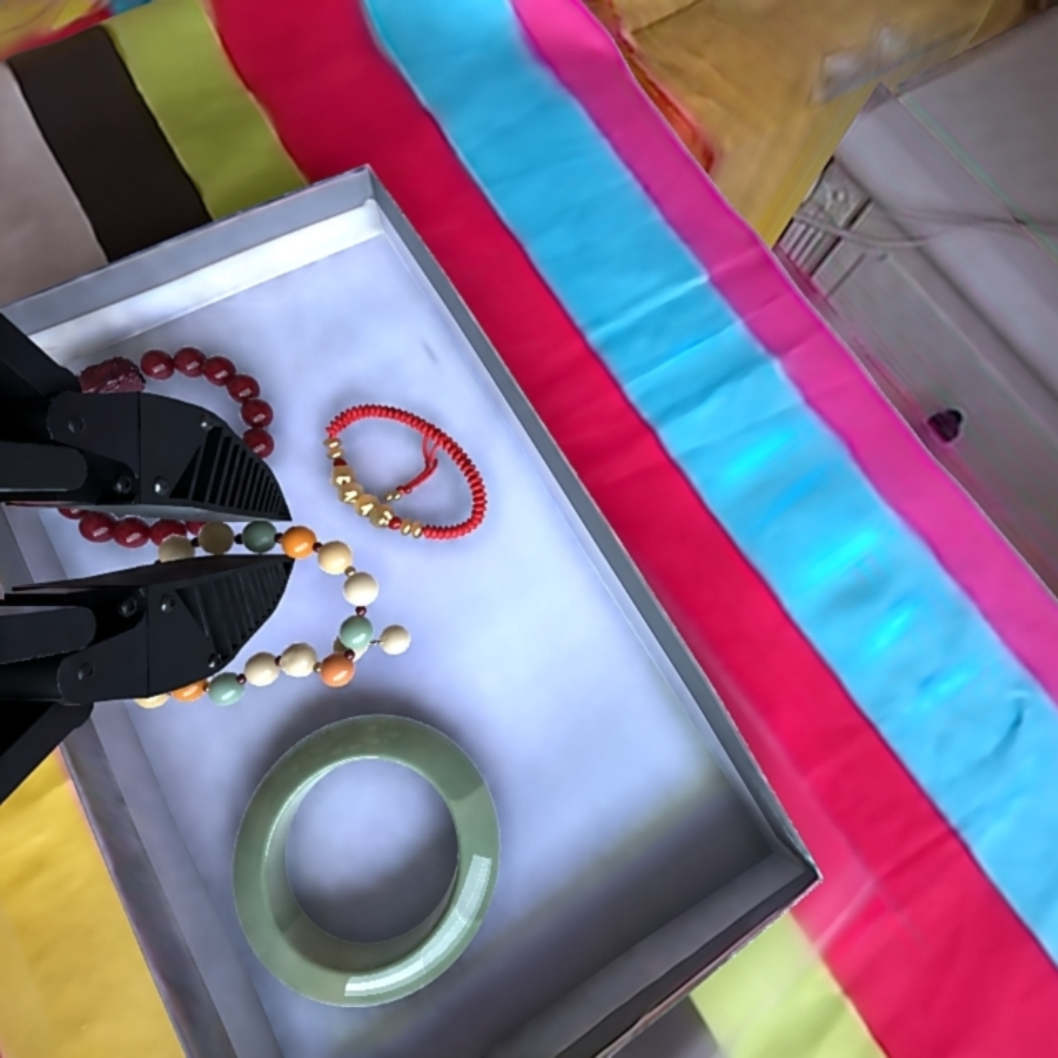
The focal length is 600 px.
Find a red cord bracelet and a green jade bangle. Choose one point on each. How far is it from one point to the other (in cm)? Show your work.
Red cord bracelet: pixel (382, 511), depth: about 22.3 cm
Green jade bangle: pixel (473, 807), depth: about 19.1 cm
Difference in the image plane: about 10.3 cm
Depth difference = 22.3 - 19.1 = 3.2 cm
Straight-line distance = sqrt(difference in the image plane^2 + depth difference^2) = sqrt(10.3^2 + 3.2^2) = 10.8 cm
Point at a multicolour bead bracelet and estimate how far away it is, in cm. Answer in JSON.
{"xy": [345, 644], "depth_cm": 16.8}
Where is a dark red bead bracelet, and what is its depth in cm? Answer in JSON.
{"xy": [188, 362], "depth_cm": 23.1}
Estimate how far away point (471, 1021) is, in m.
0.191
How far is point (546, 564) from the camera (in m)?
0.233
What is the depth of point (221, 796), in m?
0.203
